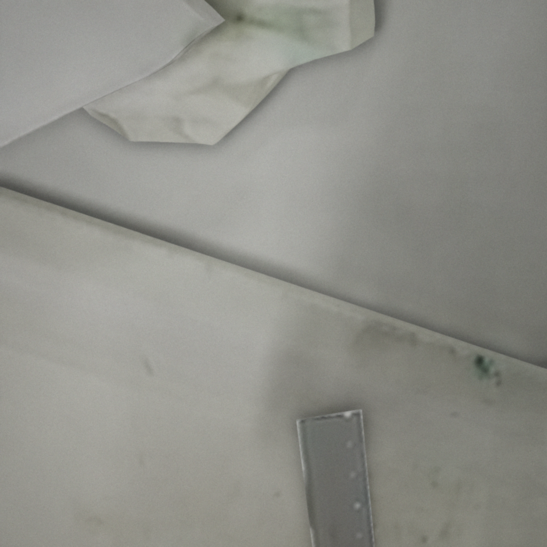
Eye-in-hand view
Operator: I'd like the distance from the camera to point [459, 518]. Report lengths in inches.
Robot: 5.5 in
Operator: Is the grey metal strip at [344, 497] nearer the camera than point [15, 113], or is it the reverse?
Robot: point [15, 113]
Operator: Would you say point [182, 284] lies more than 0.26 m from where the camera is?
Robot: nope
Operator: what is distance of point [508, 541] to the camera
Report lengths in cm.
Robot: 14.2 cm
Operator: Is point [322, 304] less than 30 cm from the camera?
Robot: yep
